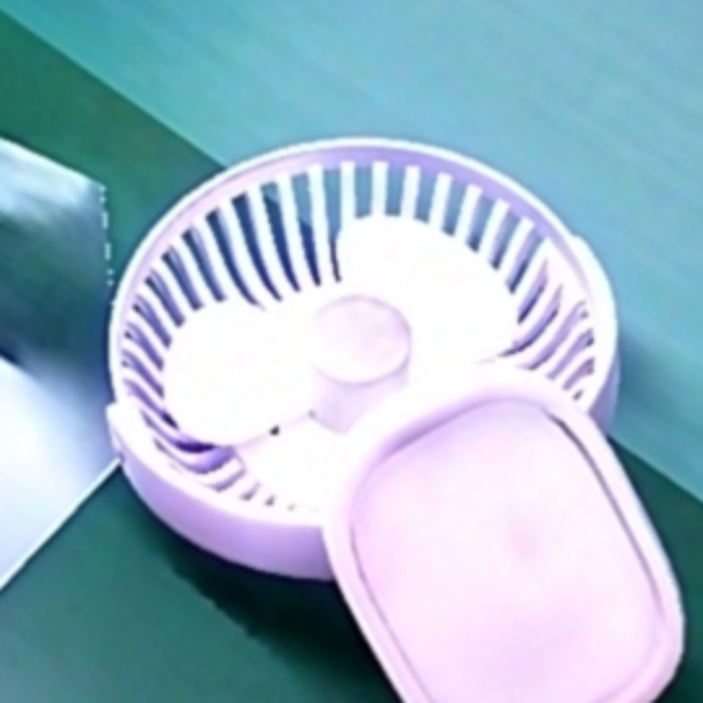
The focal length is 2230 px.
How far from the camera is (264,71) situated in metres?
0.809

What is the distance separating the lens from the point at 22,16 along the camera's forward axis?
2.714ft

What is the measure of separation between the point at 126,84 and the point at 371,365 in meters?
0.196

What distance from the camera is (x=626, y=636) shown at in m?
0.601

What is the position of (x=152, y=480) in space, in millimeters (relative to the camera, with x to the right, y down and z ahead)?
(-58, 37, 643)

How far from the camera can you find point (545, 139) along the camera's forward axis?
78.8cm

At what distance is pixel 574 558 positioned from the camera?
0.590m

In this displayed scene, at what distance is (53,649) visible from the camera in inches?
26.56

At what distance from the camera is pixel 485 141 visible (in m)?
0.788

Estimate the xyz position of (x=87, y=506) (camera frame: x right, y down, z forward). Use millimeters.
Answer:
(-84, 49, 704)

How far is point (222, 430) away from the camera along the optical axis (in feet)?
2.205

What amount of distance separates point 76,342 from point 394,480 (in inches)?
7.56
